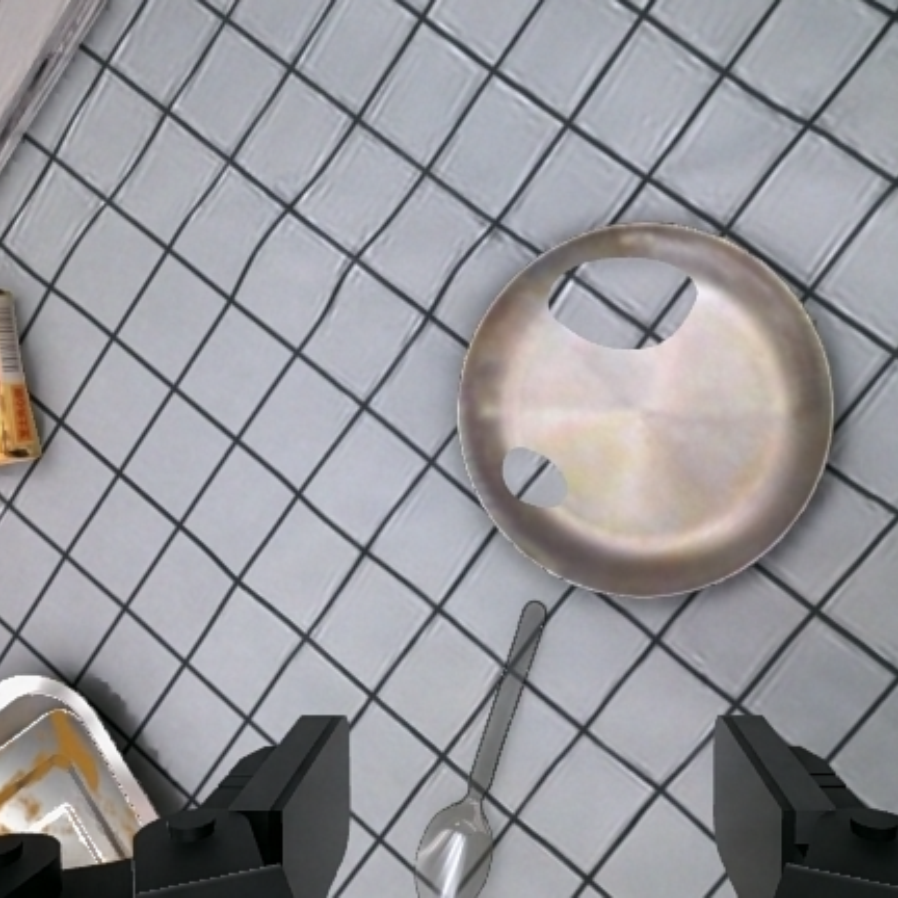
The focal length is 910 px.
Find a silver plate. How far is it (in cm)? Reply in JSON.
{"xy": [682, 435], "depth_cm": 34.5}
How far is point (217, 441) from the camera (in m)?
0.394
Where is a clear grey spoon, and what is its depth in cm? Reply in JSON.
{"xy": [456, 844], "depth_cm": 37.1}
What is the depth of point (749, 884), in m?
0.122
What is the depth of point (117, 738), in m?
0.412
